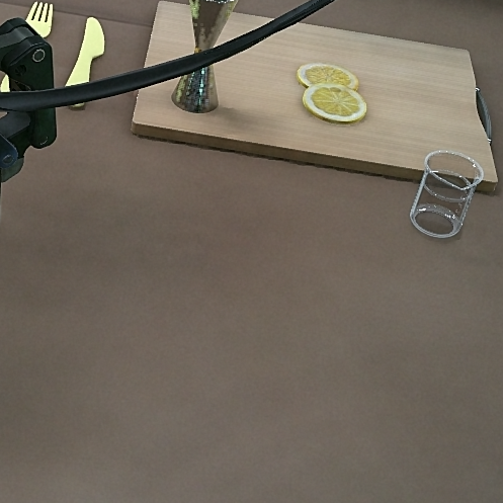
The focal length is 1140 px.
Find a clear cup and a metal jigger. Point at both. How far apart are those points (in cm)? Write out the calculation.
Clear cup: at (442, 196), depth ≈ 93.3 cm
Metal jigger: at (211, 5), depth ≈ 97.7 cm
Offset in the image plane ≈ 24.9 cm
Depth offset = 97.7 - 93.3 = 4.4 cm
Straight-line distance = sqrt(offset in the image plane^2 + depth offset^2) = sqrt(24.9^2 + 4.4^2) = 25.3 cm
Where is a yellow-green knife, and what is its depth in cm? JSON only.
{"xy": [87, 51], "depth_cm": 112.5}
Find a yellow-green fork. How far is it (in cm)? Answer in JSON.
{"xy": [44, 32], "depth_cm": 114.7}
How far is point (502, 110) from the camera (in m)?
1.14
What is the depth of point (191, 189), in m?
0.97
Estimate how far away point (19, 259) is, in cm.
87.9
